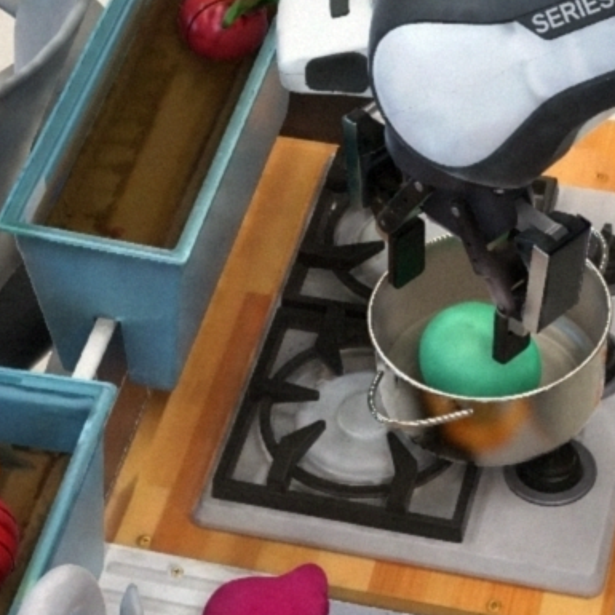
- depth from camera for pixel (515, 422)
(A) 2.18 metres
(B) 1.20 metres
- (B)
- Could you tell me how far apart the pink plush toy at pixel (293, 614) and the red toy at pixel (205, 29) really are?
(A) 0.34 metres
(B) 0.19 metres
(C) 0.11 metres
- (A)
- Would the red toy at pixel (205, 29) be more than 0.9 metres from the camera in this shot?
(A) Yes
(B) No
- (A)
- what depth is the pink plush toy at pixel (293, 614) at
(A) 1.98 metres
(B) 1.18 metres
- (B)
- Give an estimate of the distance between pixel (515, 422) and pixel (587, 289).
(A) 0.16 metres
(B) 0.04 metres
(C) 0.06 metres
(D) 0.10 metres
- (D)
